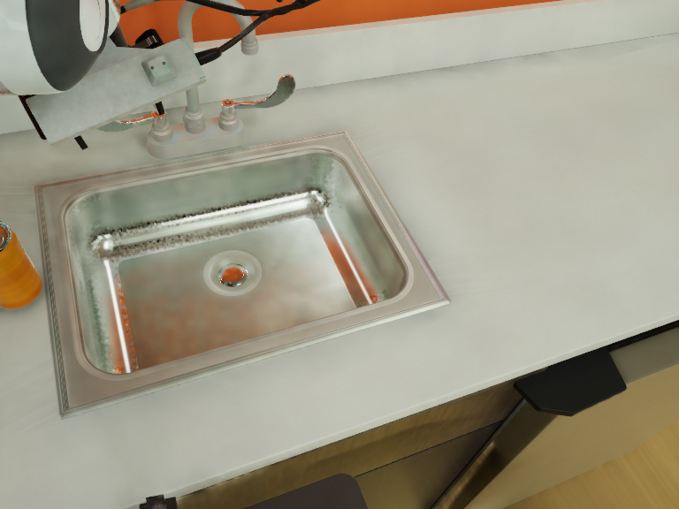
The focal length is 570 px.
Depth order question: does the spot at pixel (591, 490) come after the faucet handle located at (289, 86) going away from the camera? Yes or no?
yes
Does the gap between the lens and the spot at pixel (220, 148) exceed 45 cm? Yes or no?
yes
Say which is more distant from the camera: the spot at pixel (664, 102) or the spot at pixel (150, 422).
The spot at pixel (664, 102) is further away.
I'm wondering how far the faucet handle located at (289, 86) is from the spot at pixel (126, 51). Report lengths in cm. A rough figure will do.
Looks like 42 cm.
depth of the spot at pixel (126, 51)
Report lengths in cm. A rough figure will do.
The depth is 46 cm.
